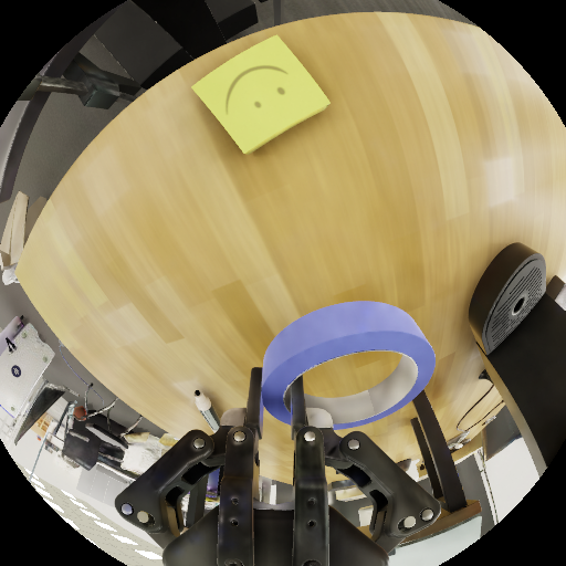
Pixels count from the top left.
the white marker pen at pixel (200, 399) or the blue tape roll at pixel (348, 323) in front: blue tape roll
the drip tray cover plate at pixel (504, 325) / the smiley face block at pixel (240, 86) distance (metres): 0.301
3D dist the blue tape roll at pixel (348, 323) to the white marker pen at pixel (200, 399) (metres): 0.209
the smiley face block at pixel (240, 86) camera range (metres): 0.078
